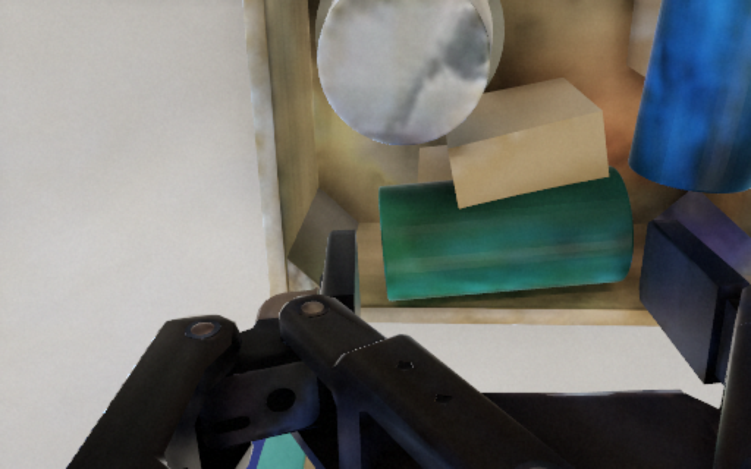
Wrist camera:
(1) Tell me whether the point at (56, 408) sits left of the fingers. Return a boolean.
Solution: true
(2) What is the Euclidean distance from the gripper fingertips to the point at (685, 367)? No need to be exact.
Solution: 5 in
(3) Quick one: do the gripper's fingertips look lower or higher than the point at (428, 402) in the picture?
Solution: higher
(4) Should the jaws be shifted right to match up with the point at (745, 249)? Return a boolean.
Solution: true
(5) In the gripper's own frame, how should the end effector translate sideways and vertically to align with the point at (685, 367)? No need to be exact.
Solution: right by 3 in / down by 3 in
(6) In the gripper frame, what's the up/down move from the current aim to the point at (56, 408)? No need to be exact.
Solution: down by 4 in
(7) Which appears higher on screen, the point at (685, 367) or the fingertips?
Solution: the fingertips
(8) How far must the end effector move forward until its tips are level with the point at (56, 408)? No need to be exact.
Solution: 3 in
